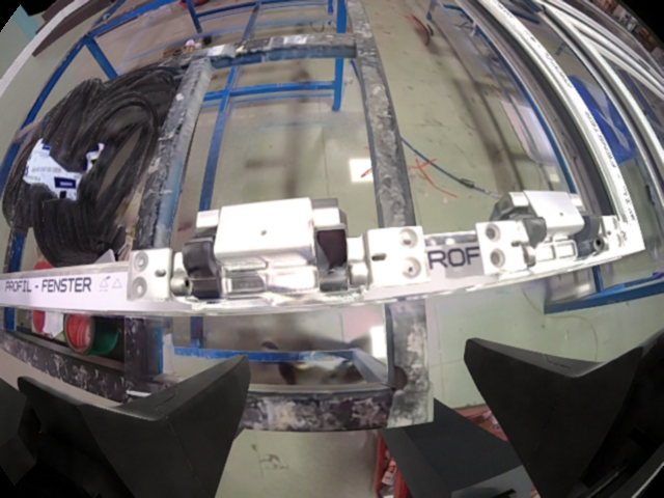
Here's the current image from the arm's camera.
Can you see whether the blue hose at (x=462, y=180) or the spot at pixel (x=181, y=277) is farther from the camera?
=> Looks like the blue hose at (x=462, y=180).
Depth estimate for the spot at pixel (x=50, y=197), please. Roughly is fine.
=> About 25 centimeters.
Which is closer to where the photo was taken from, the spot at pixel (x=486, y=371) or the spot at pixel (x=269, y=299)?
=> The spot at pixel (x=486, y=371) is closer to the camera.
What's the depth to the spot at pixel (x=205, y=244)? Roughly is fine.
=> 18 centimeters.
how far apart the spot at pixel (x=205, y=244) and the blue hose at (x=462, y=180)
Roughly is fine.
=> Roughly 132 centimeters.
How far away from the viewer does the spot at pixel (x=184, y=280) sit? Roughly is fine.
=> I'd estimate 17 centimeters.
